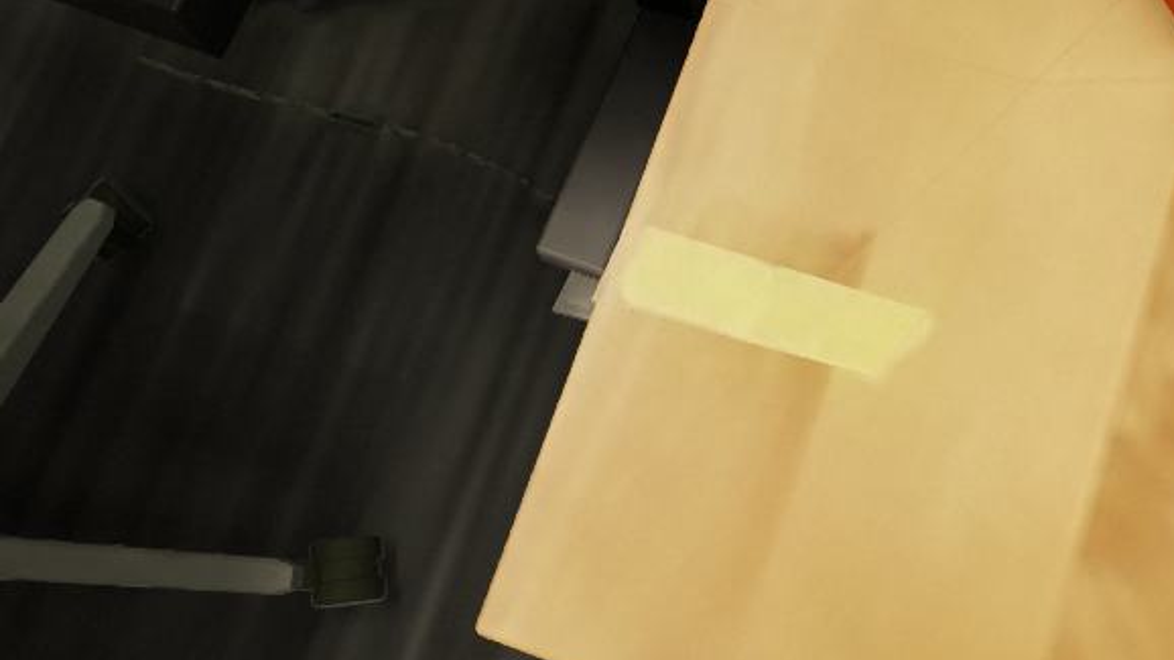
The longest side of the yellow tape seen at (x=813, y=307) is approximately 0.09 m.
